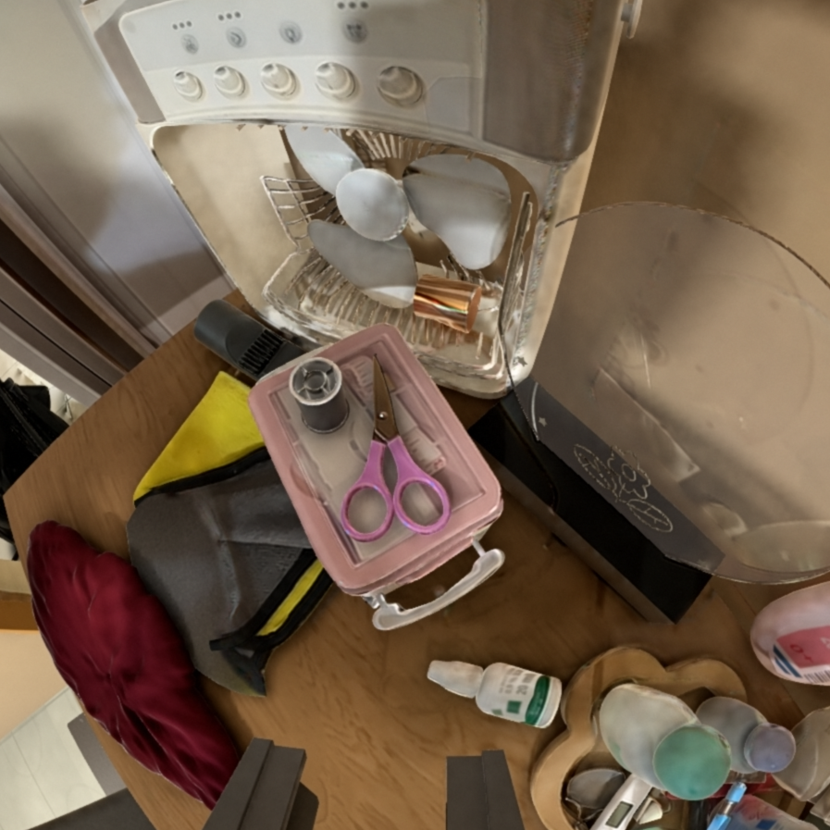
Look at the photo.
To be in line with the clear round disc at pixel x=672, y=363, the fingertips should slide 9.9 cm to the right.
As shown by the wrist cam, the gripper reaches the clear round disc at pixel x=672, y=363 in aim by moving up.
From the end effector fingertips to the maroon fabric at pixel x=129, y=630 it is 25.3 cm.
Measured from the fingertips, the surface at x=459, y=431 is 17.5 cm away.
To center the surface at x=556, y=515 on the tool axis, the gripper moves 7.8 cm to the right and 0.0 cm up.
Centering the tool tip on the pink lotion bottle at pixel x=789, y=628 calls for a sideways translation of 21.8 cm to the right.
